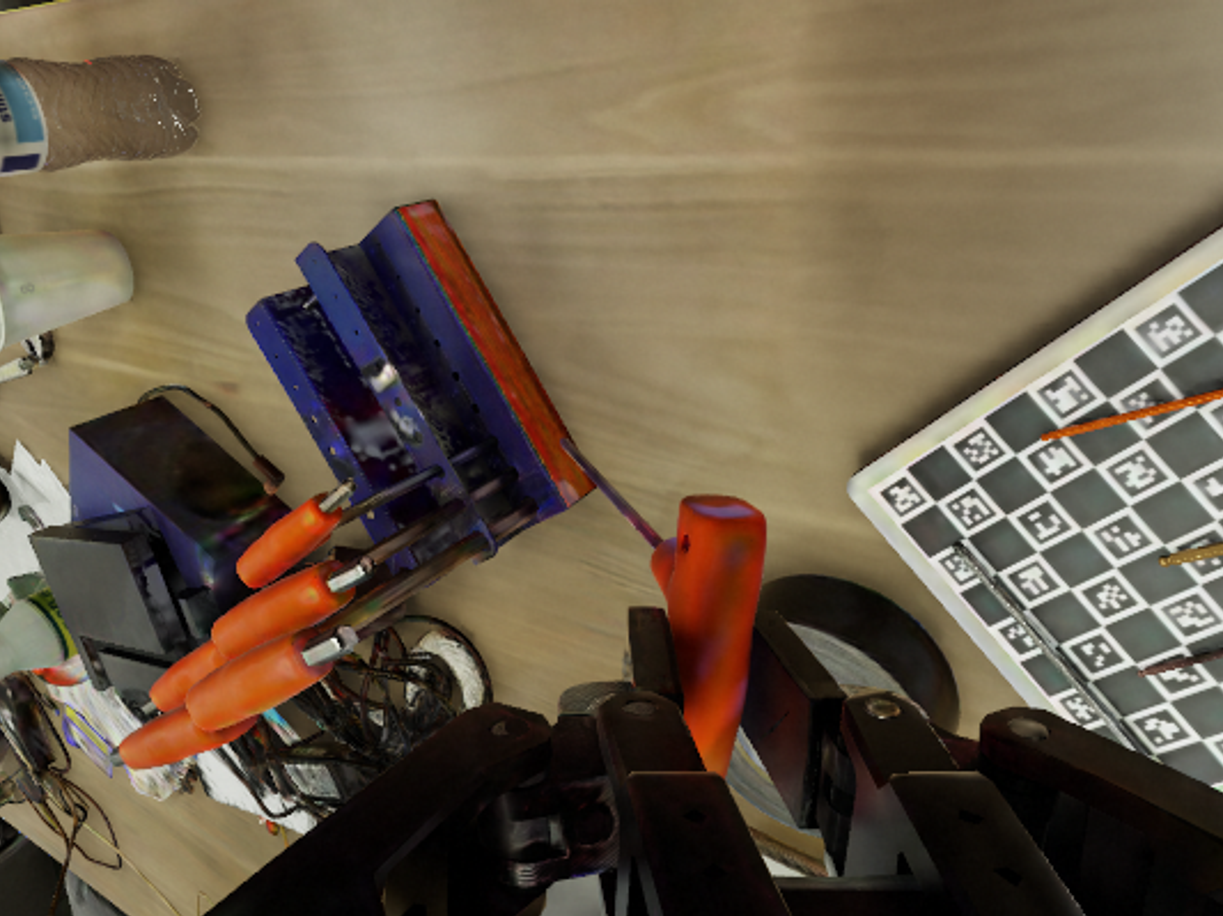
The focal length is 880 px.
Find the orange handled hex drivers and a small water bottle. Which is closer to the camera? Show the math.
Orange handled hex drivers: pixel (230, 689), depth ≈ 33.0 cm
Small water bottle: pixel (86, 106), depth ≈ 52.2 cm
Depths: 33.0 < 52.2
Answer: orange handled hex drivers
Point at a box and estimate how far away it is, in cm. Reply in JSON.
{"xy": [177, 492], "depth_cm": 67.5}
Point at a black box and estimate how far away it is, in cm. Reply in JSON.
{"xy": [134, 653], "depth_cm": 69.9}
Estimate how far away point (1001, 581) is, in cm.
38.5
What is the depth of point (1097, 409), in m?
0.34
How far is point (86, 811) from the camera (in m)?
1.27
